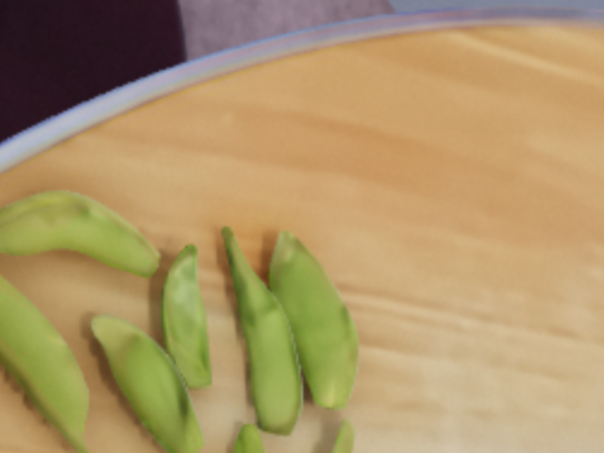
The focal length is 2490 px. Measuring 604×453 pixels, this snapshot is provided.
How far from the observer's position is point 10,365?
1.912 feet

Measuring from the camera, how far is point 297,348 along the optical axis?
0.64 metres

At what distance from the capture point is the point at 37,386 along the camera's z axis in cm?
58.5

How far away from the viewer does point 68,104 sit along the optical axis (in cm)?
158.6

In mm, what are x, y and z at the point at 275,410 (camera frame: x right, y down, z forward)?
(-7, 47, 633)

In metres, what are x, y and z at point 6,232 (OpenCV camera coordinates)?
(-0.070, 0.001, 0.590)

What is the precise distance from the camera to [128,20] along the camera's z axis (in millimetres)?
1649

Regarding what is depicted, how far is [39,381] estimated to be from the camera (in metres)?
0.59

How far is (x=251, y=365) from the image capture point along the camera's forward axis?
636 millimetres

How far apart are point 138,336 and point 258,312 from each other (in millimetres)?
42

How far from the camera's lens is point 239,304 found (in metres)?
0.64

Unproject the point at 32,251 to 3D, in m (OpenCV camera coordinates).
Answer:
(-0.064, 0.006, 0.594)

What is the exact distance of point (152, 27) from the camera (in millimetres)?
1666
